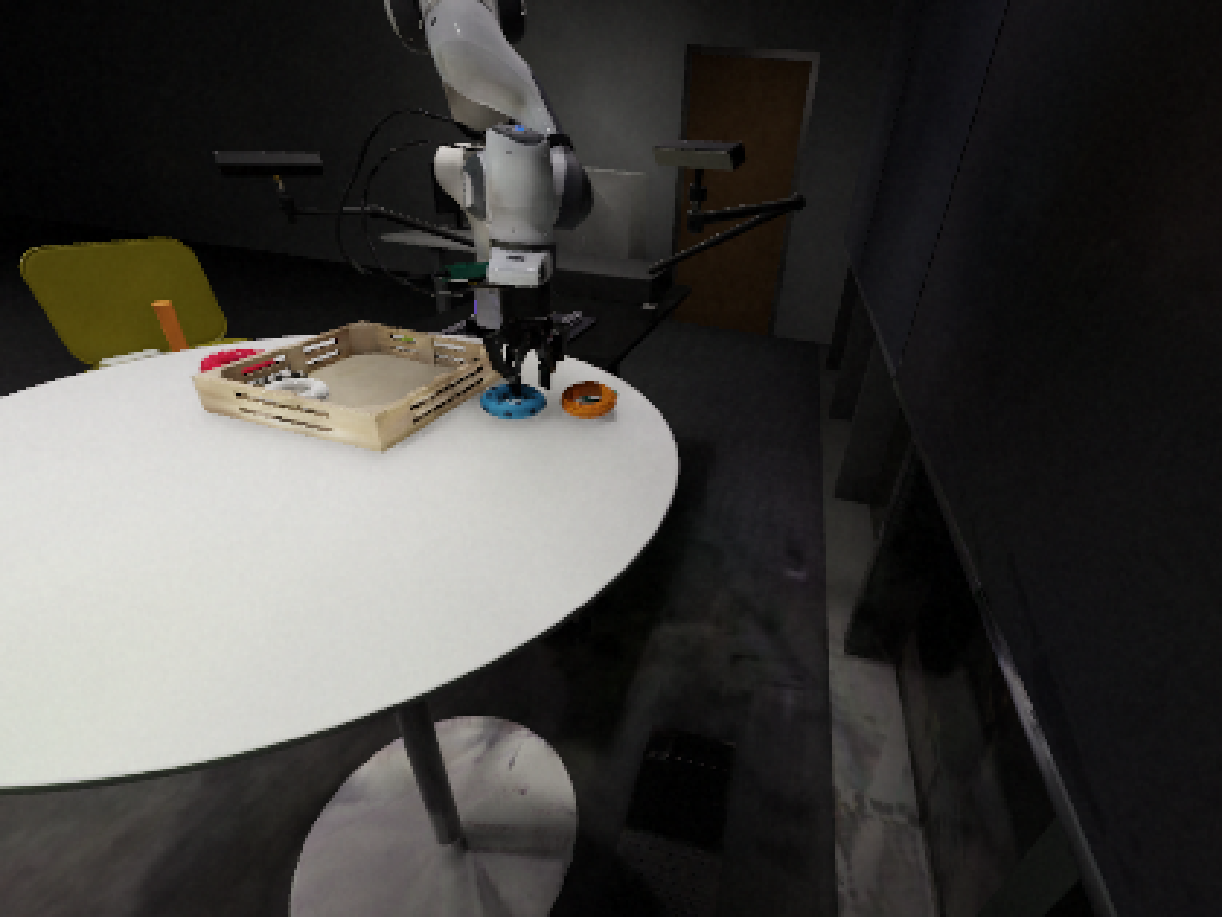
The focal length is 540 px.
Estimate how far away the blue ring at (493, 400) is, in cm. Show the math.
Actual size ~ 9.7 cm
Opposite edges: (480, 401), (546, 401)
Size in the image = 546 - 480 = 66 px
Distance from the camera = focal length * actual size / size in the image = 540 * 9.7 / 66 = 79.4 cm
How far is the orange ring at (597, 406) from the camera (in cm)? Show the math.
Actual size ~ 8.9 cm
Opposite edges: (559, 400), (616, 400)
Size in the image = 616 - 559 = 57 px
Distance from the camera = focal length * actual size / size in the image = 540 * 8.9 / 57 = 84.3 cm
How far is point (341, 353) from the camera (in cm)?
93.2
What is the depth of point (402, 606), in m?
0.479
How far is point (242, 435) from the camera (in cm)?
69.8
